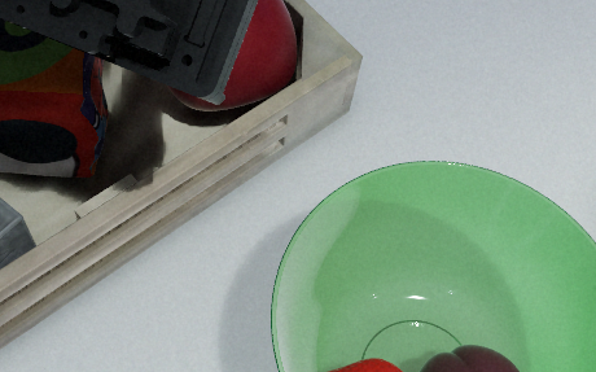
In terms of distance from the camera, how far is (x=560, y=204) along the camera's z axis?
43.9 cm

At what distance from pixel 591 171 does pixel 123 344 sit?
0.930 feet

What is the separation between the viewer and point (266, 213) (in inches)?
16.53

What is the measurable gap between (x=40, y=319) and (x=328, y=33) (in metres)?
0.206

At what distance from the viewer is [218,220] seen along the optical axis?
0.415 m

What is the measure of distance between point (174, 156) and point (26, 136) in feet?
0.261

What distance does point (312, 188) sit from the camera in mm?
430

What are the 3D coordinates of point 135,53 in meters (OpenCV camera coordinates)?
(-0.049, -0.040, 0.239)

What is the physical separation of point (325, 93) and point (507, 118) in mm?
124

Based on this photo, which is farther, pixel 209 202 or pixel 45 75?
pixel 209 202

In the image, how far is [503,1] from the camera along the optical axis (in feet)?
1.684

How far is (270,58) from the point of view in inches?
15.46

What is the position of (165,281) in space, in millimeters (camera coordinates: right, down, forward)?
(-67, 49, 396)

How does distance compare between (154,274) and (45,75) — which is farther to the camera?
(154,274)

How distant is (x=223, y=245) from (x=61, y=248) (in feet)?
0.298

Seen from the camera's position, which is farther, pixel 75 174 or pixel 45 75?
pixel 75 174

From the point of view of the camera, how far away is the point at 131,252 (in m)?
0.392

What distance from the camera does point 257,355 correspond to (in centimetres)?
38.0

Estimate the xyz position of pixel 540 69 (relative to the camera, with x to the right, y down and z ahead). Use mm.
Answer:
(156, -75, 487)

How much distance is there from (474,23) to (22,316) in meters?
0.324

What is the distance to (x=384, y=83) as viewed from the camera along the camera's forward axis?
1.544ft
